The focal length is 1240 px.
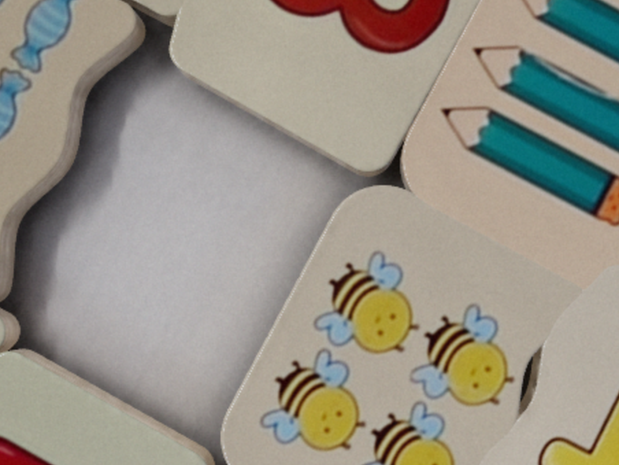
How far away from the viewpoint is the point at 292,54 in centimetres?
13.2

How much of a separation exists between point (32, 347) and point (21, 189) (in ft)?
0.059

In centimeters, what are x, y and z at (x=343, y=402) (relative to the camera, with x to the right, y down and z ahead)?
(0.4, 1.8, 13.0)

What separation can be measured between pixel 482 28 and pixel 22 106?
49mm

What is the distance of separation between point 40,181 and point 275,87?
2.7 centimetres

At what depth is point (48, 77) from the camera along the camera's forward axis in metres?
0.133

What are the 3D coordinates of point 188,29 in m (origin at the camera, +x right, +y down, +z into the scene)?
(-0.013, -0.021, 0.132)

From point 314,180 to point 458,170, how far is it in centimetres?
1.7

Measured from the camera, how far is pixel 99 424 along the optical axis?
13.1 cm

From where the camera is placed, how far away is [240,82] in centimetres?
13.2

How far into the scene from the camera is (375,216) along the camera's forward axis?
0.428 ft

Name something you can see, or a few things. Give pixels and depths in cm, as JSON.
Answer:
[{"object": "picture tile", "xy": [560, 169], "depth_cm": 13.0}]

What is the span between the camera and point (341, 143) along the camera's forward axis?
13.1cm

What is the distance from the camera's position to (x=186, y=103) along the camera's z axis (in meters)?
0.139

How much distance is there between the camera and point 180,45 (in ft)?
0.434
